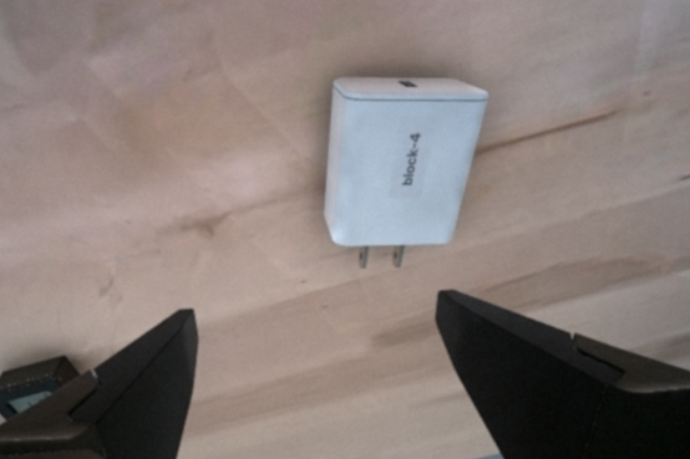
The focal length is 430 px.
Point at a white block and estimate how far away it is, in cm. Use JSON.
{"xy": [395, 136], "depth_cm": 11.8}
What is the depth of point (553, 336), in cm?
7.7
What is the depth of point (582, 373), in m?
0.07
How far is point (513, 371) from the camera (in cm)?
8.1
